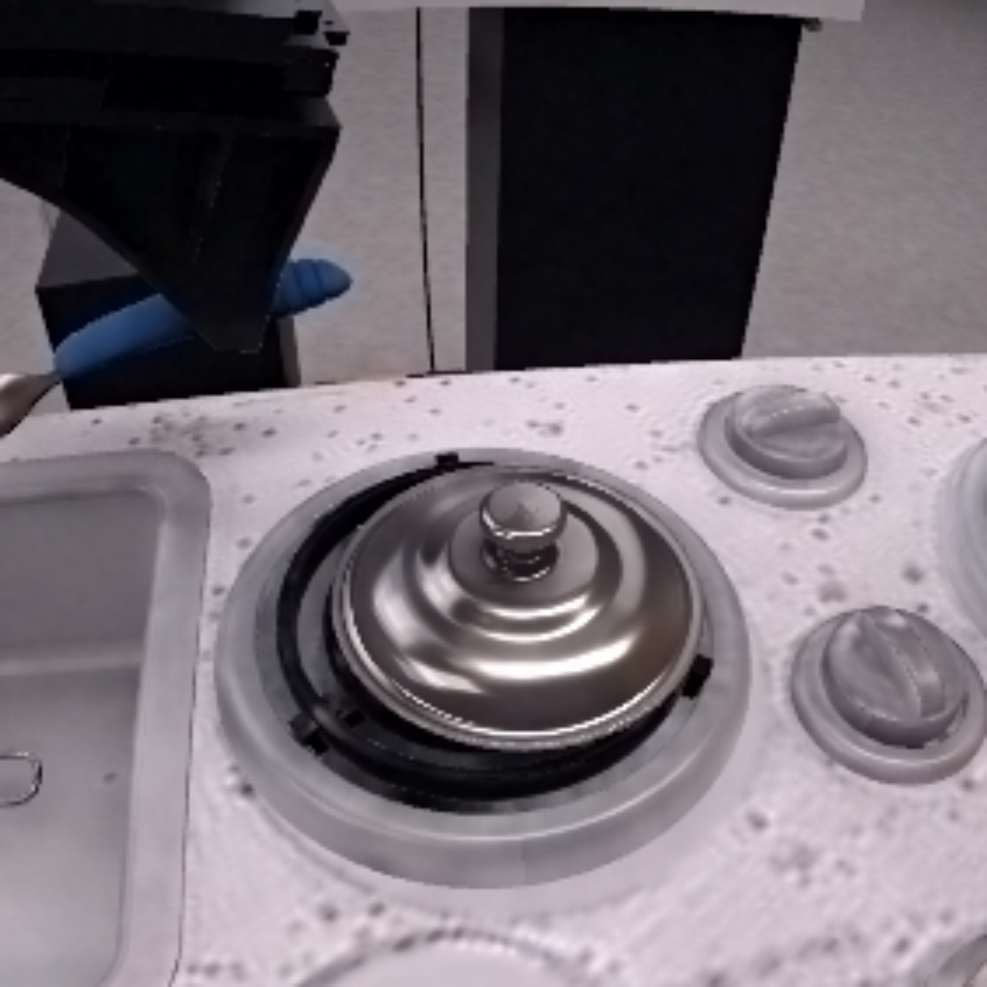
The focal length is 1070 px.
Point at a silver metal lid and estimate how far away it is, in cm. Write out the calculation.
Position in the image: (428, 582)
Endpoints: (332, 607), (702, 607)
Span in the image = 702 - 332 = 370 px
Physical span ≈ 8.7 cm
Depth = focal length * physical span / span in the image = 1070 * 8.7 / 370 = 25.2 cm
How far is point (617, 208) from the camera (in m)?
0.50
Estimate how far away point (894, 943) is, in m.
0.22
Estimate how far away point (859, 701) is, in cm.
24.7
